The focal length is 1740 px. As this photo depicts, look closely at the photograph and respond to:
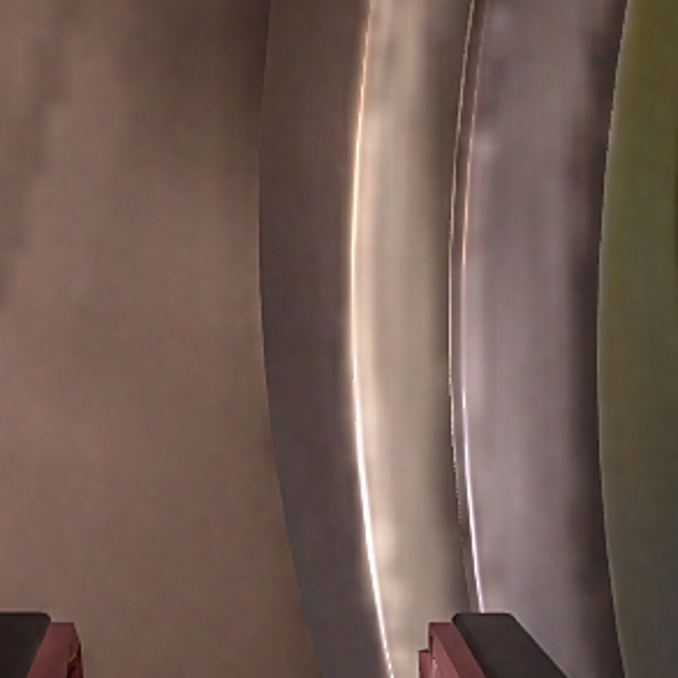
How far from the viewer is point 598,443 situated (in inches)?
11.16

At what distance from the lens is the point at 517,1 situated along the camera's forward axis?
0.854 feet

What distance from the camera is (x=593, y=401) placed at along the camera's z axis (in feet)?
0.918

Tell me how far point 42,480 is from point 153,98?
7.6 cm

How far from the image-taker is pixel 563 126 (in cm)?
26.4

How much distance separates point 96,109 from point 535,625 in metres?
0.119

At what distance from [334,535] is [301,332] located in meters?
0.036

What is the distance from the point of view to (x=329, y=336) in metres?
0.294

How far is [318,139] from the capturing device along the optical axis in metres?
0.292

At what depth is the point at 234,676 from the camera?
35.3cm

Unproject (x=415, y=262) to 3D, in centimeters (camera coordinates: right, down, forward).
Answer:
(1.2, -1.2, 28.3)

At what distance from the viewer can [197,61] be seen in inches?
12.48

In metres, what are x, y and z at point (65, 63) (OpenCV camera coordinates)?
(-0.049, -0.050, 0.310)

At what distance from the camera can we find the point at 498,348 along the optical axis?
0.899 feet

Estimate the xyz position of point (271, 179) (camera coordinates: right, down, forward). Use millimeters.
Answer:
(-12, -29, 319)

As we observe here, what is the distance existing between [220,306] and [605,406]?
0.076m
